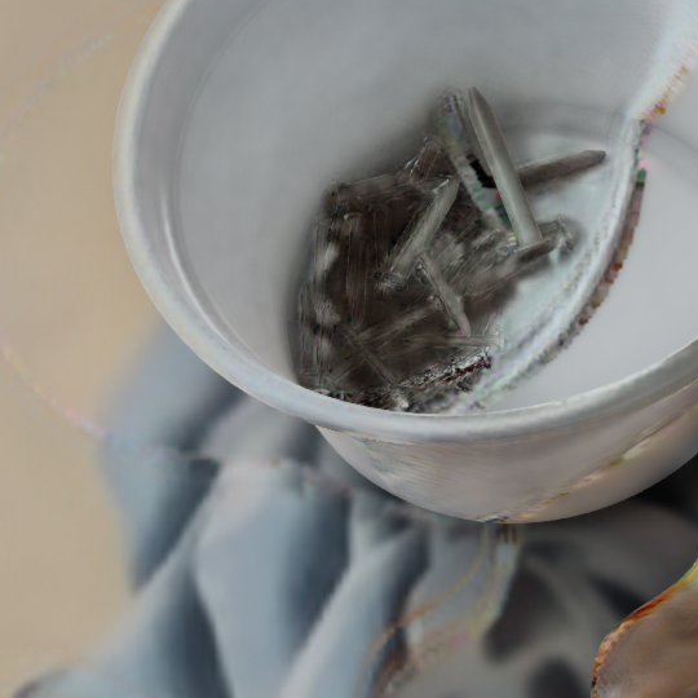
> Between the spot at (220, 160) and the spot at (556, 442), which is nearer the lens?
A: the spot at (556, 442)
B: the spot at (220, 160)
A
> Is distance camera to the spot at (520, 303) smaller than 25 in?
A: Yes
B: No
A
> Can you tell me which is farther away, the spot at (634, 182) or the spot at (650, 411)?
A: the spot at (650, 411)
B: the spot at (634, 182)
B
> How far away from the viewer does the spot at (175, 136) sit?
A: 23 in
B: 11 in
B
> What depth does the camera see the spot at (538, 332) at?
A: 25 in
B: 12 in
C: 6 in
B
